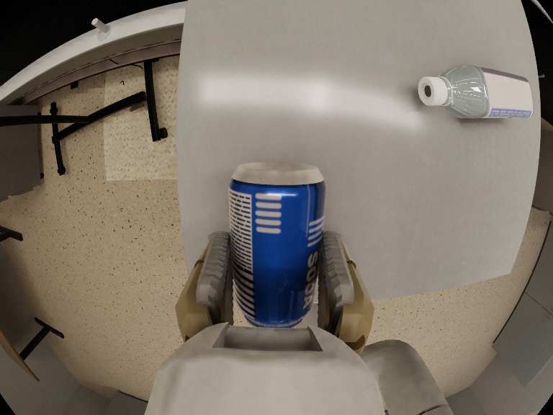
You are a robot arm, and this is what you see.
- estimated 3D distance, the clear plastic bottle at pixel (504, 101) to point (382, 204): 20 cm.
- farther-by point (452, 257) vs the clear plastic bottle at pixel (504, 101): 12 cm.
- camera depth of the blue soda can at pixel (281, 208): 12 cm.
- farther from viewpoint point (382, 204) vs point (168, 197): Point (168, 197).
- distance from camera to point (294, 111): 21 cm.
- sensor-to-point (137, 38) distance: 55 cm.
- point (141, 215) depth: 116 cm.
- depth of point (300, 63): 19 cm.
